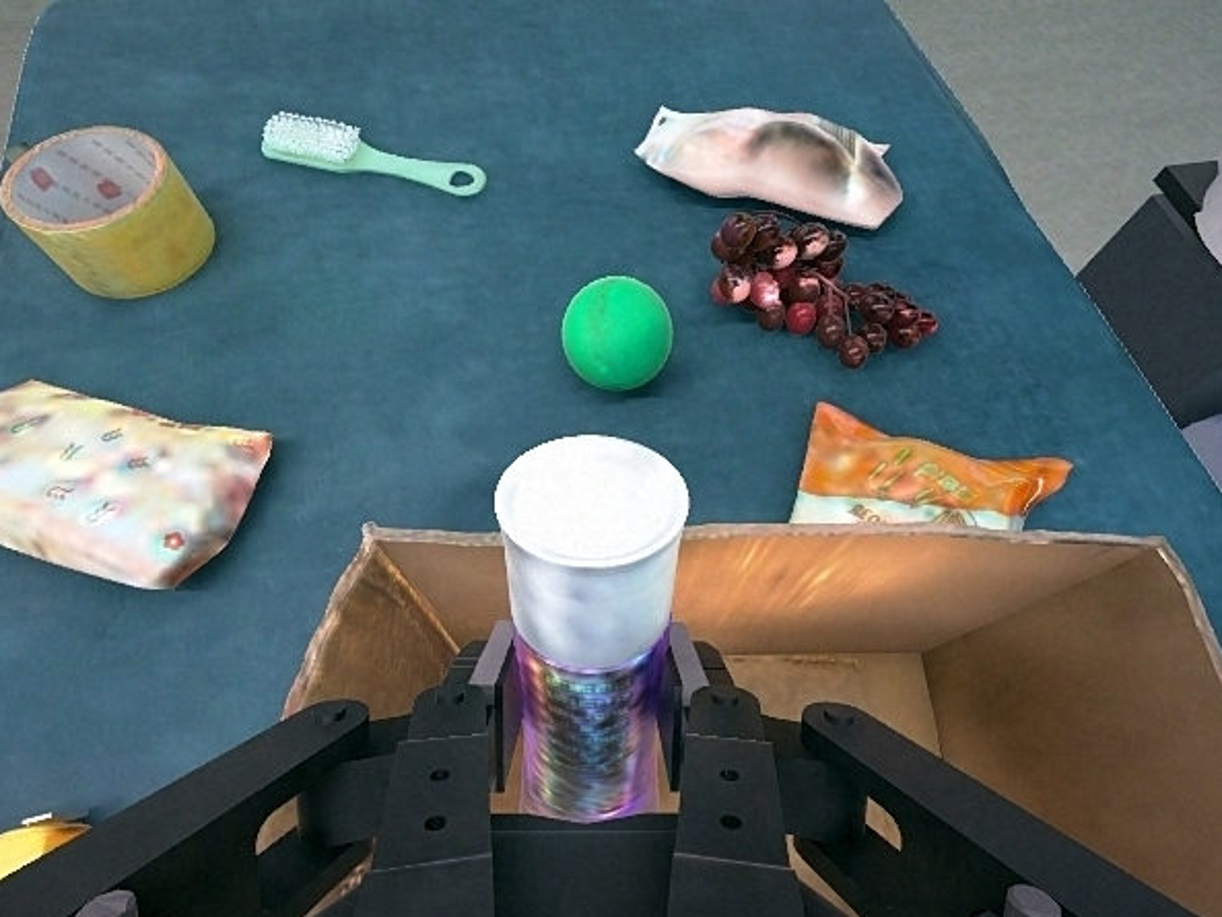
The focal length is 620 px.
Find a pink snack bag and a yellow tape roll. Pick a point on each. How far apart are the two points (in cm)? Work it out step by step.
Pink snack bag: at (796, 172), depth ≈ 42.0 cm
Yellow tape roll: at (149, 215), depth ≈ 36.3 cm
Difference in the image plane ≈ 39.7 cm
Depth difference = 42.0 - 36.3 = 5.7 cm
Straight-line distance = sqrt(difference in the image plane^2 + depth difference^2) = sqrt(39.7^2 + 5.7^2) = 40.1 cm
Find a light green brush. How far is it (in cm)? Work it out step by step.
Location: (332, 155)
Edges: (266, 132), (486, 178)
Span in pixels = sqrt((486 - 266)^2 + (178 - 132)^2) = 225 px
True span ≈ 16.2 cm
Depth = focal length * true span / span in pixels = 620 * 16.2 / 225 = 44.6 cm
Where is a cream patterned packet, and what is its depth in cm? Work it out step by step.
Location: (38, 495)
Edges: (58, 564), (96, 398)
Span in pixels = sqrt((96 - 58)^2 + (564 - 398)^2) = 170 px
True span ≈ 8.9 cm
Depth = focal length * true span / span in pixels = 620 * 8.9 / 170 = 32.5 cm
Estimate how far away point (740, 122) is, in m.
0.423
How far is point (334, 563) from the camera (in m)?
0.326
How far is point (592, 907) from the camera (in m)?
0.066
